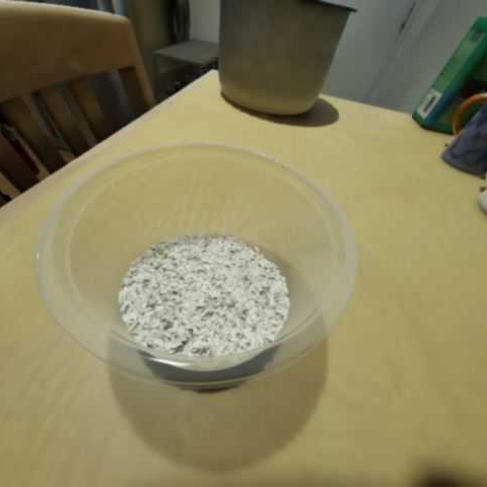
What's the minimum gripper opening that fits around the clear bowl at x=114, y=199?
Around 12.1 centimeters.
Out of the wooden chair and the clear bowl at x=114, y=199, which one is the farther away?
The wooden chair.
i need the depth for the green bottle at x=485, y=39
Around 35.7 centimeters.
